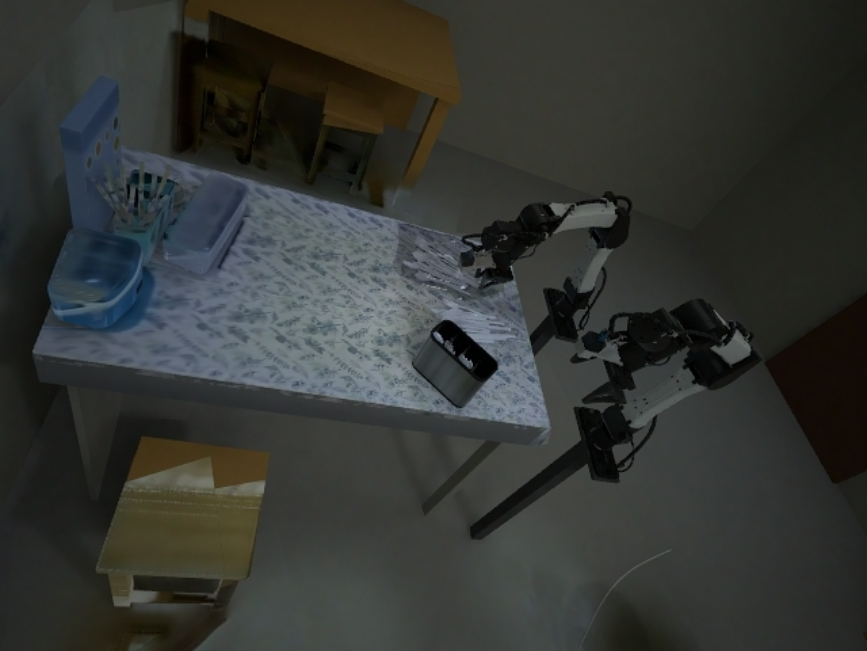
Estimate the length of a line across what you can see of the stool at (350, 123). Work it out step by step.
Physical span ≈ 45.0 cm
Opposite edges: (339, 178), (358, 91)
Apparent span = √((358 − 339)² + (178 − 91)²) = 89 px
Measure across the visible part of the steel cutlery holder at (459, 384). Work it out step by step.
Physical span ≈ 17.2 cm
Opposite edges: (426, 339), (480, 388)
Apparent span = √((480 − 426)² + (388 − 339)²) = 73 px
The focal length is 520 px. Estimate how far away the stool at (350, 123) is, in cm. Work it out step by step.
Depth = focal length × physical span ÷ apparent span = 520 × 45.0 ÷ 89 = 262.9 cm
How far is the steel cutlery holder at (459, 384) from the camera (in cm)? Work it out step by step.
Depth = focal length × physical span ÷ apparent span = 520 × 17.2 ÷ 73 = 122.5 cm
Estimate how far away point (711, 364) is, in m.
1.112
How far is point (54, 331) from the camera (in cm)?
100.7
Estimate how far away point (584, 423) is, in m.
1.392
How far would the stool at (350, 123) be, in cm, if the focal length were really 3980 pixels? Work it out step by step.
Depth = focal length × physical span ÷ apparent span = 3980 × 45.0 ÷ 89 = 2012.4 cm
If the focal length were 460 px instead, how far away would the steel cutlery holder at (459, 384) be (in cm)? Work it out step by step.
Depth = focal length × physical span ÷ apparent span = 460 × 17.2 ÷ 73 = 108.4 cm
